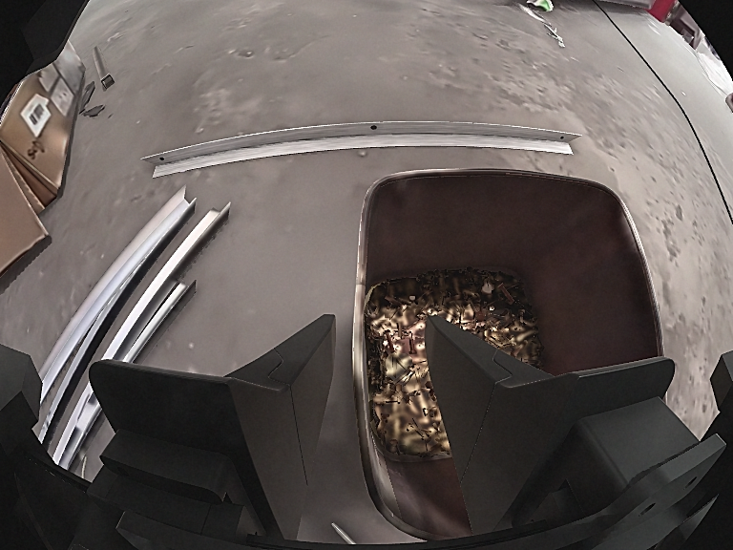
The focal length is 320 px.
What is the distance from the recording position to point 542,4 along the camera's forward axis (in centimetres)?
43.0

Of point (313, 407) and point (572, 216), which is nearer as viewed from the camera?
point (313, 407)

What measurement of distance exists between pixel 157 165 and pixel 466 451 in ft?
1.253

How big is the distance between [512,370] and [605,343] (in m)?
0.092

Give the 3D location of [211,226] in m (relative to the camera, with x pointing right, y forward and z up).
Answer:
(-0.135, 0.254, 0.042)

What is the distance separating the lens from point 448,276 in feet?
0.639

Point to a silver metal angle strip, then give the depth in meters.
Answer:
[357,138], 0.298 meters

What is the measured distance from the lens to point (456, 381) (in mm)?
79

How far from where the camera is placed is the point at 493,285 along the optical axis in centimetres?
19.2

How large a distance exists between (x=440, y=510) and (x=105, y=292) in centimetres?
33.0

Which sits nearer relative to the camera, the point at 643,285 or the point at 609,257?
the point at 643,285

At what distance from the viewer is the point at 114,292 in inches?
9.53

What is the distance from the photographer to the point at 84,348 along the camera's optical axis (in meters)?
0.225

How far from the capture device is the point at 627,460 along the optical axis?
29mm

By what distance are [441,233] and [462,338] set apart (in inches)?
2.88

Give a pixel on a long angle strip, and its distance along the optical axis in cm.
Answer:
(160, 292), 23.5 cm

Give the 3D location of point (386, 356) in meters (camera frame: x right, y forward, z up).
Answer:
(0.011, 0.179, -0.047)

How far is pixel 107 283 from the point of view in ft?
0.805

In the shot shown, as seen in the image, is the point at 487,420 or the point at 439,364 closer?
the point at 487,420
